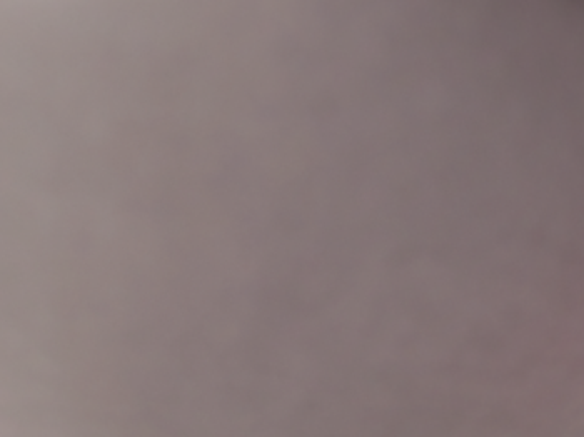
the spot at <359, 404> range from camera: 0.076 metres
the spot at <484, 75> camera distance: 0.056 metres
depth of the spot at <321, 366>: 0.072 metres
camera-to-spot at <209, 242> distance: 0.062 metres
